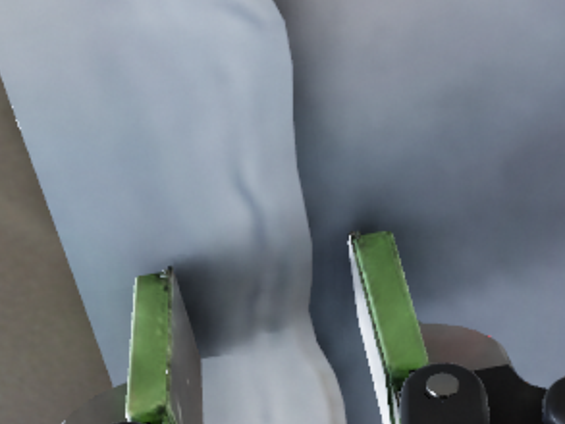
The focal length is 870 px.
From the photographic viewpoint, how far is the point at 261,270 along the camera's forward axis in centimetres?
15.9

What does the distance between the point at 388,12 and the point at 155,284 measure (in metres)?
0.061

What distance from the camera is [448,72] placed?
144 millimetres

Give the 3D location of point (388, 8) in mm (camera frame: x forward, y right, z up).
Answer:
(137, 16, 32)

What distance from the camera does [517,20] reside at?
0.459 feet

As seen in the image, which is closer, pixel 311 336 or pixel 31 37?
pixel 31 37

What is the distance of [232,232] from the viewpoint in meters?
0.154

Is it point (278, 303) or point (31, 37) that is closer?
point (31, 37)

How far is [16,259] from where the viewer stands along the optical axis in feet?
0.520

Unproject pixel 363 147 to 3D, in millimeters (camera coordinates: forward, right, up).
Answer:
(150, 14, 11)

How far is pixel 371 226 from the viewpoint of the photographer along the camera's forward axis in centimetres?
15.9

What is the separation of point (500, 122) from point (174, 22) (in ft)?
0.189

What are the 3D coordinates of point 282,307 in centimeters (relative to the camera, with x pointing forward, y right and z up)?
(16.4, 0.0, -1.8)

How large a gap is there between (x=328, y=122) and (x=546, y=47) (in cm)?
3.7

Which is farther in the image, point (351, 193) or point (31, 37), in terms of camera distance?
point (351, 193)

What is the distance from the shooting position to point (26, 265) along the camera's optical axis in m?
0.159

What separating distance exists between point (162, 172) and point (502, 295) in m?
0.071

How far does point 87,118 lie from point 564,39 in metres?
0.078

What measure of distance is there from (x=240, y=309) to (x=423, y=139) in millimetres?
46

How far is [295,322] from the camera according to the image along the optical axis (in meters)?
0.166

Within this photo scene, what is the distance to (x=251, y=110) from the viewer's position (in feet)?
0.462
